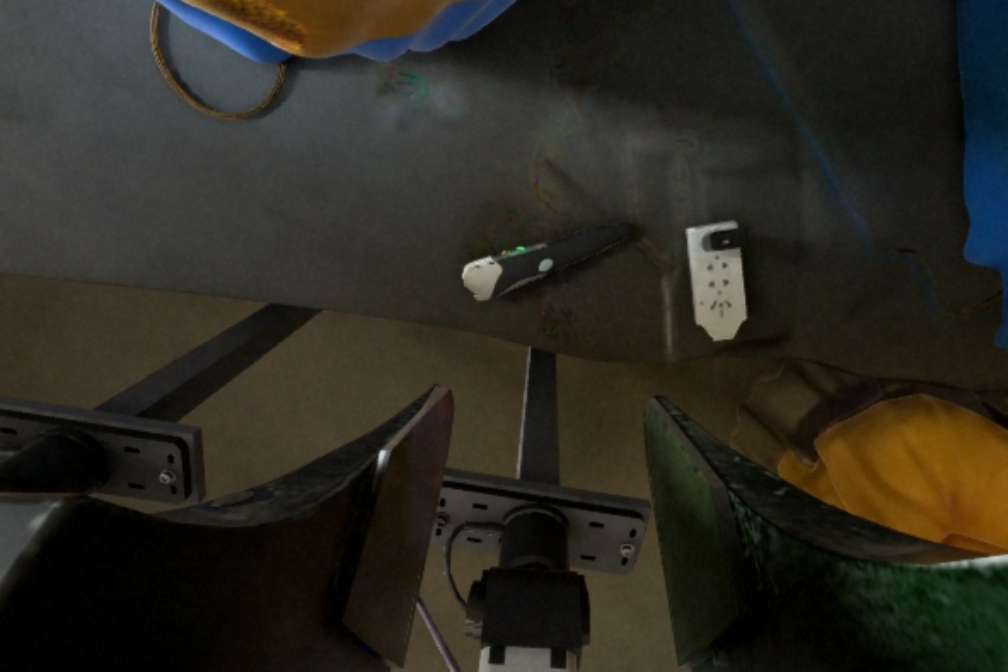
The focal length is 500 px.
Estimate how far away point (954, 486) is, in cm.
65.1
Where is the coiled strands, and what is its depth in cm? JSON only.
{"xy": [270, 96], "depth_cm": 46.9}
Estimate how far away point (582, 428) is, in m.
1.145
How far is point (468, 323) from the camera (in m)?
0.573
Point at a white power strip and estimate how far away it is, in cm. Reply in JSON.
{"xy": [725, 307], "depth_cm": 51.1}
